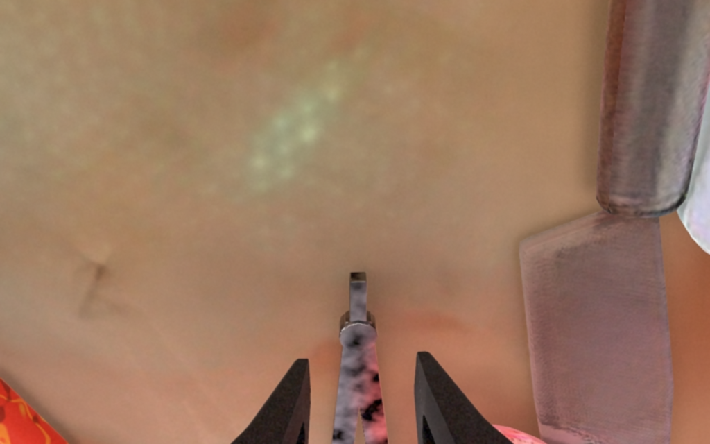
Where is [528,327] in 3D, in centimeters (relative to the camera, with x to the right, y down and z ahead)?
(5.3, 3.2, 14.9)

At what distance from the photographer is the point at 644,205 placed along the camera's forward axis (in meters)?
0.11

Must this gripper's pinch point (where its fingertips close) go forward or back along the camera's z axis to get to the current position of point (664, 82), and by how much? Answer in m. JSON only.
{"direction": "back", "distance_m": 0.026}

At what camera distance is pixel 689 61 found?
0.10 meters

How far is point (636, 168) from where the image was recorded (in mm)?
110

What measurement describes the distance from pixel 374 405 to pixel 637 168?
0.11 metres

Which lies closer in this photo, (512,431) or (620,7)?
(620,7)

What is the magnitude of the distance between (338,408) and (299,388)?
0.06 metres

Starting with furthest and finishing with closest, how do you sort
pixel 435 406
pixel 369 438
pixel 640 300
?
pixel 369 438 → pixel 640 300 → pixel 435 406

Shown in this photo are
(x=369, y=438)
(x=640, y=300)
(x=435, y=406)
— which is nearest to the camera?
(x=435, y=406)

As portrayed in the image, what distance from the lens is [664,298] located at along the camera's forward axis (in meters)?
0.14

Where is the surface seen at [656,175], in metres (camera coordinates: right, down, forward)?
(0.068, -0.010, 0.109)

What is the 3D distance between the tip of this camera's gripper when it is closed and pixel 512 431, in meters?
0.06

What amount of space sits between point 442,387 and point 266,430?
0.04m

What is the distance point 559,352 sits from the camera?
0.15 meters

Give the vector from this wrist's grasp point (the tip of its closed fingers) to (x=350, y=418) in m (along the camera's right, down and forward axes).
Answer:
(-0.003, 0.028, 0.040)

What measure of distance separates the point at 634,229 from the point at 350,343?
8.5 cm

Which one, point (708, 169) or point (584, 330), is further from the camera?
point (584, 330)

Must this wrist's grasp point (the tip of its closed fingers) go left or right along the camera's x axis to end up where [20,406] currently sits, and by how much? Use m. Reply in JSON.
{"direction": "left", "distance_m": 0.114}

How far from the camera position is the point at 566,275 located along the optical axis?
13.6cm

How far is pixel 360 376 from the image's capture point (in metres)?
0.16

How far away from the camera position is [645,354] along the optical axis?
150 mm

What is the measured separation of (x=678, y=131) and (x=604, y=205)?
0.92 inches

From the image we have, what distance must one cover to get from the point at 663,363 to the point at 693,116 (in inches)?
3.40

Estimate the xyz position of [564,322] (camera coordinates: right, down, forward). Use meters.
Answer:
(0.062, 0.030, 0.144)

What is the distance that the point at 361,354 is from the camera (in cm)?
15.1

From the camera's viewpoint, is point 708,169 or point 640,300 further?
point 640,300
